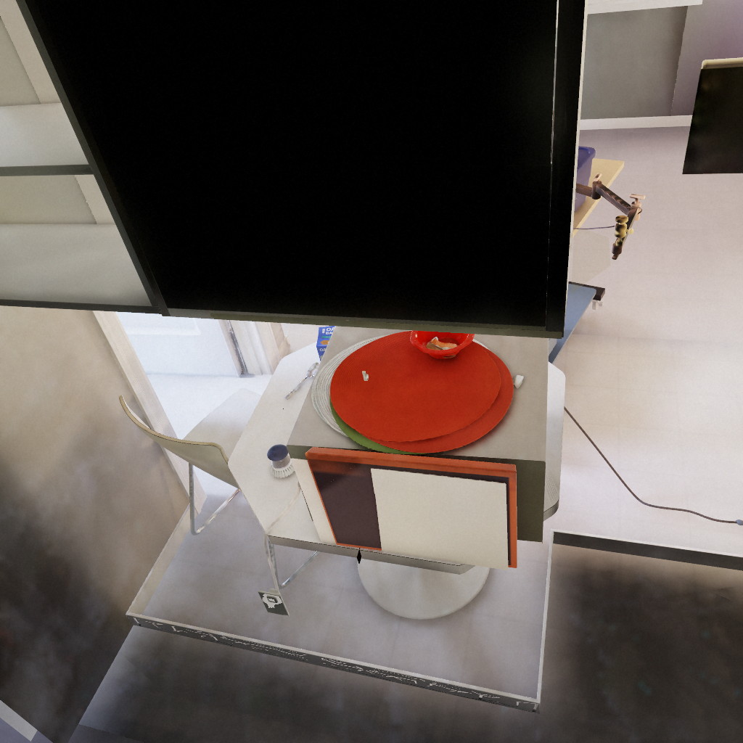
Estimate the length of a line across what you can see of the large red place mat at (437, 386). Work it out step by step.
Physical span ≈ 39.1 cm
Edge pixels: (330, 386), (500, 386)
Span in pixels = 500 - 330 = 170 px
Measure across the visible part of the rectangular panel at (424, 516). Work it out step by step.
Physical span ≈ 28.0 cm
Edge pixels: (377, 511), (507, 526)
Span in pixels = √((507 - 377)² + (526 - 511)²) = 131 px
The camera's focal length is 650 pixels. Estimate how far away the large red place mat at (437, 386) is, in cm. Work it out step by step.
Depth = focal length · physical span / span in pixels = 650 · 39.1 / 170 = 149.5 cm
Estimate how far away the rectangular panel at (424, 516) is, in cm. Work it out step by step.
Depth = focal length · physical span / span in pixels = 650 · 28.0 / 131 = 138.9 cm
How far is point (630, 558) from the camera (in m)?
2.209
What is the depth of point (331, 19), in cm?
75.9
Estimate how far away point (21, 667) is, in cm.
181.5
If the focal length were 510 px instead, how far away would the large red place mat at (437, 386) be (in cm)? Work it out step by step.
Depth = focal length · physical span / span in pixels = 510 · 39.1 / 170 = 117.3 cm
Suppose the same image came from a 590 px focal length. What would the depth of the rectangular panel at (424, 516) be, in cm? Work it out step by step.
Depth = focal length · physical span / span in pixels = 590 · 28.0 / 131 = 126.1 cm
